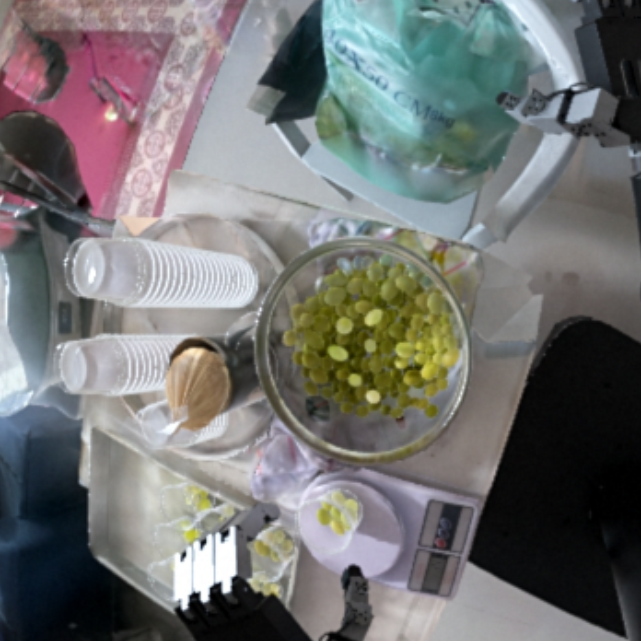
sensor-to-green plastic bag @ (396, 76) distance (inches): 24.4
depth margin the point at (544, 454) over the point at (369, 395) (inches): 9.9
the plastic cup @ (74, 367) distance from lens (inches): 20.4
the point at (629, 4) depth (inches): 12.8
the point at (236, 533) camera depth (inches): 18.1
depth of the point at (476, 264) (inches): 22.7
nearer item, the point at (48, 129) vs the point at (477, 109): point at (477, 109)
the green plastic bag @ (396, 76)–the plastic cup @ (74, 367) distance (inches): 21.8
